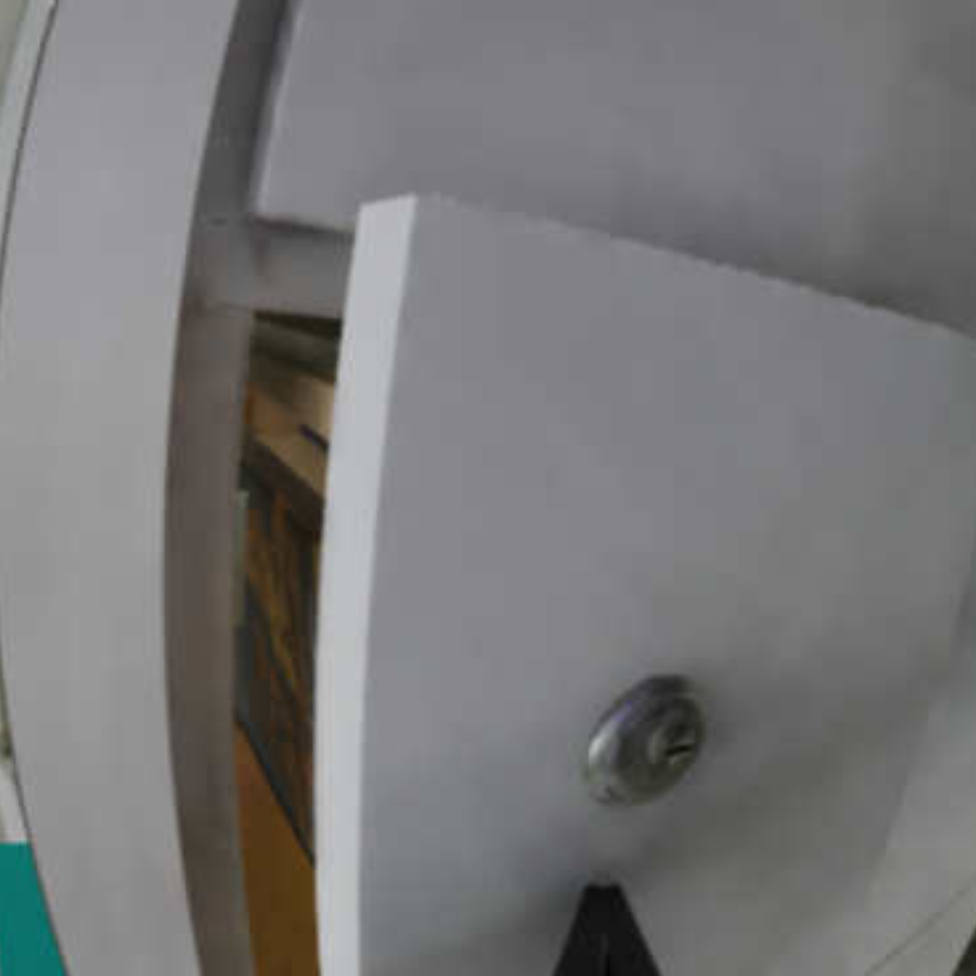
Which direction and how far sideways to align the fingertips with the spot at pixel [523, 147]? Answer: left 0.7 inches
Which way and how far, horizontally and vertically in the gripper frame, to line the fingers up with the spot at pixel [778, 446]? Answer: right 1.1 inches / up 3.1 inches
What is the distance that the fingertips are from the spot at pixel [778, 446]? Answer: 3.3 inches
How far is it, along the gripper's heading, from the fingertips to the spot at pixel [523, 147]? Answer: 2.2 inches
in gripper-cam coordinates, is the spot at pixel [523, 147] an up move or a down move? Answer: up
